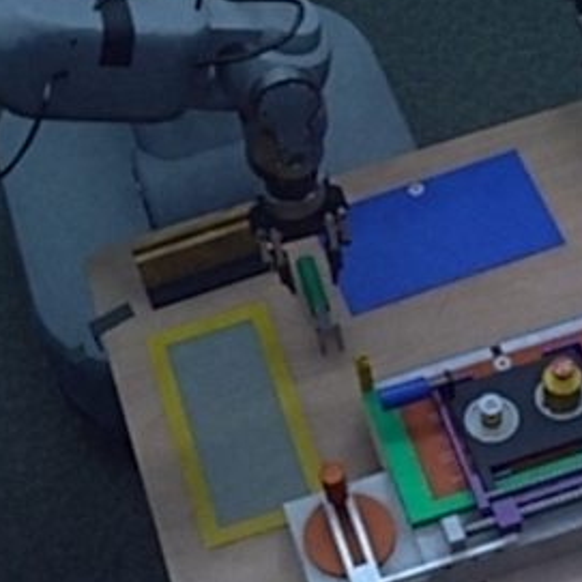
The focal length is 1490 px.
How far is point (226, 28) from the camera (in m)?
1.151
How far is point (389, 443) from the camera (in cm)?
135.9
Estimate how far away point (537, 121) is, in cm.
162.5
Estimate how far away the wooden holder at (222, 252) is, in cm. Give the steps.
Physical span: about 7.1 cm
Edge pixels: (189, 225), (211, 292)
Apparent span = sqrt((211 - 189)^2 + (292 - 225)^2) = 71 px
Depth = focal length * physical span / apparent span = 1490 * 7.1 / 71 = 149.0 cm
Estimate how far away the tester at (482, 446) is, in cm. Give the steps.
Physical span: about 21.5 cm
Edge pixels: (453, 356), (522, 568)
Apparent span = sqrt((522 - 453)^2 + (568 - 356)^2) = 223 px
Depth = focal length * physical span / apparent span = 1490 * 21.5 / 223 = 143.7 cm
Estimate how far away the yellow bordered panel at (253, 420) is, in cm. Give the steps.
Physical span: about 12.6 cm
Edge pixels: (176, 444), (300, 406)
Apparent span = sqrt((300 - 176)^2 + (444 - 406)^2) = 130 px
Depth = focal length * physical span / apparent span = 1490 * 12.6 / 130 = 144.4 cm
